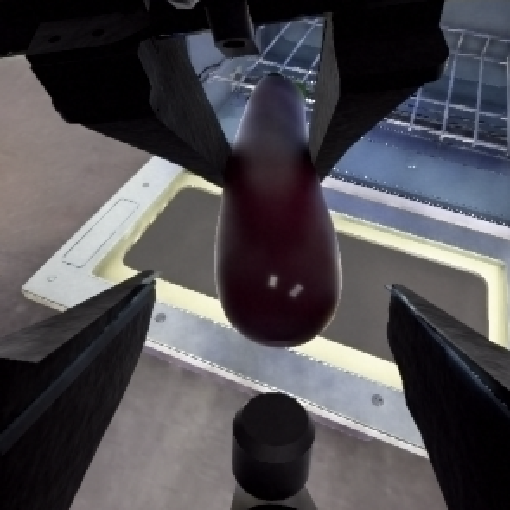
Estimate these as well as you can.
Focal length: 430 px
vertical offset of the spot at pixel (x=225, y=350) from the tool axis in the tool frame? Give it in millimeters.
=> In the gripper frame, the vertical correction needed to align with the spot at pixel (x=225, y=350) is 73 mm down.
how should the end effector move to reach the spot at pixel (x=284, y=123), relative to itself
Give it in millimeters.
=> Should be 4 mm to the right, 43 mm up and 63 mm forward.
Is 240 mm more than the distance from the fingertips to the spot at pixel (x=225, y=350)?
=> yes
